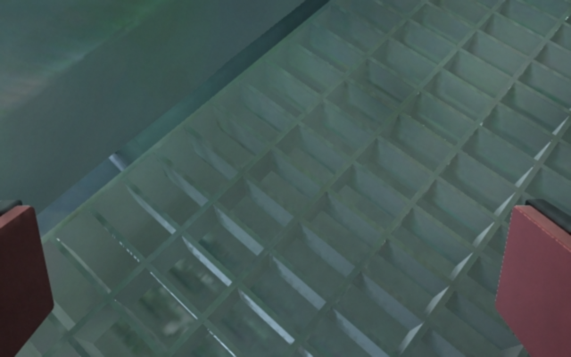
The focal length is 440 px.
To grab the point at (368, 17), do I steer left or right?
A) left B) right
B
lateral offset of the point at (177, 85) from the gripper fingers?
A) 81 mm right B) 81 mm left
B
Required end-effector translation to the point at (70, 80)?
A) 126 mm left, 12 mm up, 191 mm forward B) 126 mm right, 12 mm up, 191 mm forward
A
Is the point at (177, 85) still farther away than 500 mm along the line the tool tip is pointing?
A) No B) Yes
A
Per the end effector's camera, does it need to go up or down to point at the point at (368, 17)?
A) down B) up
B
